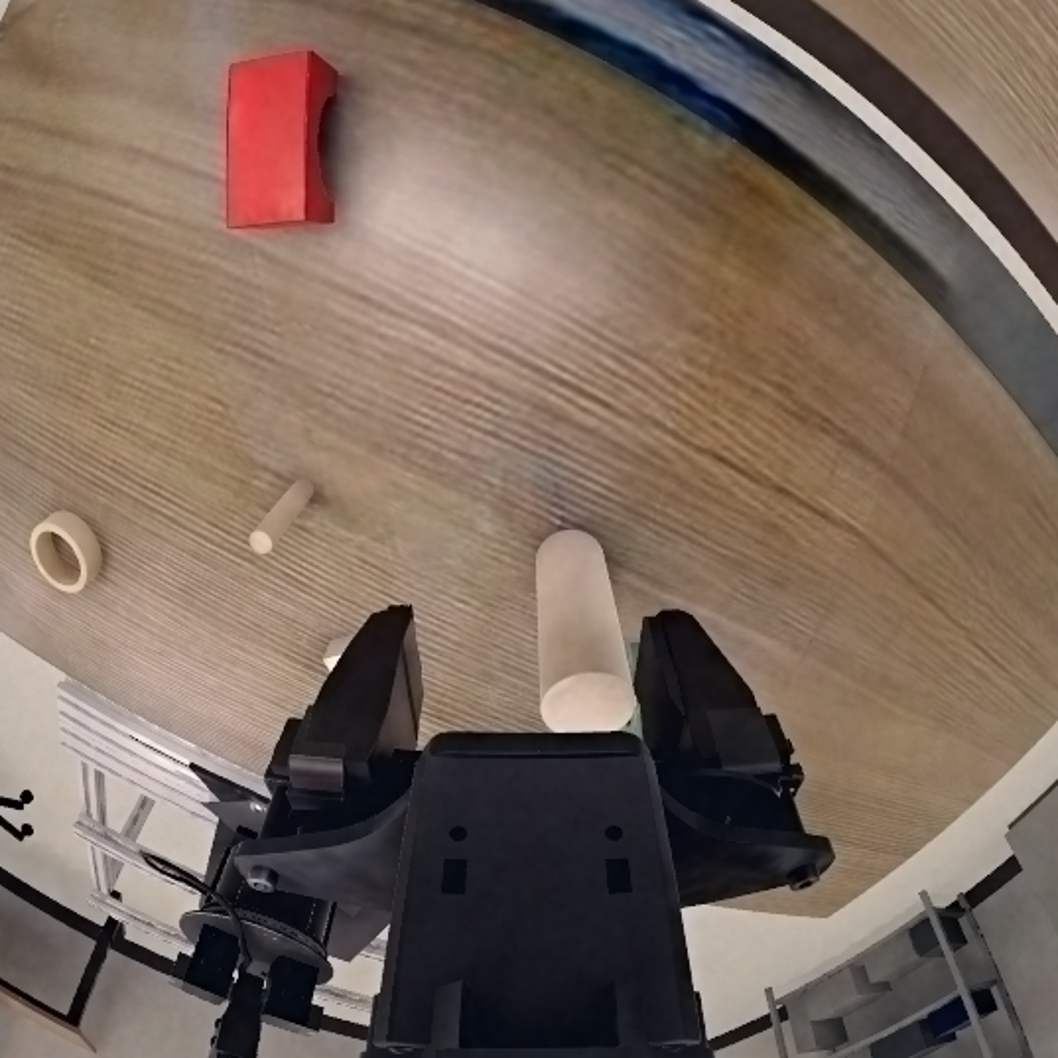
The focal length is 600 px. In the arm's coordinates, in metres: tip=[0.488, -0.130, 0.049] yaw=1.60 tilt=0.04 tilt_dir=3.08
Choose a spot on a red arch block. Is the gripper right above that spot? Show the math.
Red arch block: pixel (263, 164)
Where the gripper would land: (528, 471)
Gap right in the picture ≈ -0.085 m
Gap up in the picture ≈ 0.121 m
Picture right, in the arm's axes = (cos(yaw), sin(yaw)) = (cos(1.60), sin(1.60)) = (-0.029, 1.000)
Picture up, in the arm's axes = (-sin(yaw), cos(yaw)) = (-1.000, -0.029)
Move = gap right × picture right + gap up × picture up = -0.085 × (-0.029, 1.000) + 0.121 × (-1.000, -0.029) = (-0.119, -0.089) m
Goal = tip + move = (0.488, -0.130) + (-0.119, -0.089) = (0.369, -0.219) m
Length of the move = √((-0.119)² + (-0.089)²) = 0.149 m
Lined up (within 0.02 m)? 0.149 ≥ 0.02, so no
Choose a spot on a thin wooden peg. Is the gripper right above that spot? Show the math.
Thin wooden peg: pixel (278, 521)
Where the gripper would land: (528, 471)
Gap right in the picture ≈ -0.090 m
Gap up in the picture ≈ -0.003 m
Picture right, in the arm's axes = (cos(yaw), sin(yaw)) = (cos(1.60), sin(1.60)) = (-0.029, 1.000)
Picture up, in the arm's axes = (-sin(yaw), cos(yaw)) = (-1.000, -0.029)
Move = gap right × picture right + gap up × picture up = -0.090 × (-0.029, 1.000) + (-0.003) × (-1.000, -0.029) = (0.006, -0.090) m
Goal = tip + move = (0.488, -0.130) + (0.006, -0.090) = (0.494, -0.220) m
Length of the move = √(0.006² + (-0.090)²) = 0.090 m
Lined up (within 0.02 m)? 0.090 ≥ 0.02, so no
